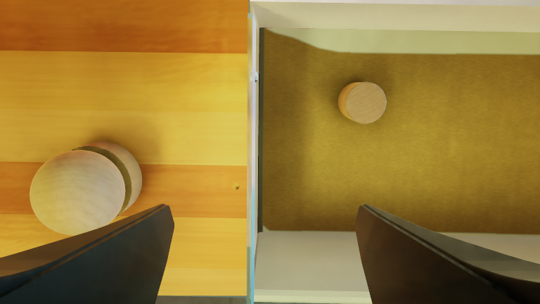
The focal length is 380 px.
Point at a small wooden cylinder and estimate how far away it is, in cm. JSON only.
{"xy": [371, 98], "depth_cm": 26.4}
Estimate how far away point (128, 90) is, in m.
0.205
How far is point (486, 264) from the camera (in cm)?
6.2
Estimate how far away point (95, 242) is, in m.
0.077
